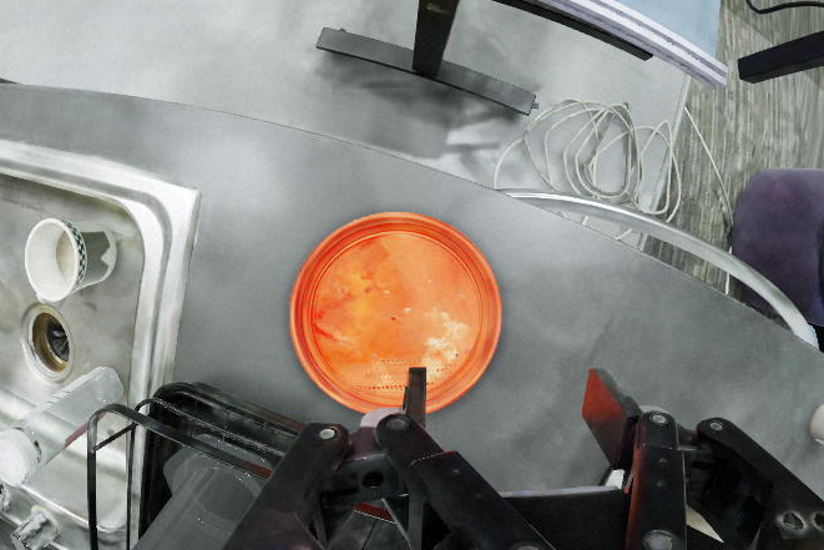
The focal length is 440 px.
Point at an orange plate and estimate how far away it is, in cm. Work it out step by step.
Location: (369, 299)
Edge pixels: (289, 313), (502, 313)
Size in pixels = 502 - 289 = 213 px
Physical size: about 16.0 cm
Distance = focal length * physical size / size in pixels = 440 * 16.0 / 213 = 33.1 cm
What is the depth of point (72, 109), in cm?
27.0
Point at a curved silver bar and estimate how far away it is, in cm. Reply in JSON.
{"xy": [739, 267], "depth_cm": 42.1}
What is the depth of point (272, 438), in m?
0.34
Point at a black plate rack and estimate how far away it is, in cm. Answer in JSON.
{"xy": [215, 454], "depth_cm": 22.3}
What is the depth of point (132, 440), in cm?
26.4
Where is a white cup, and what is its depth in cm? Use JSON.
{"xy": [81, 265], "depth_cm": 35.1}
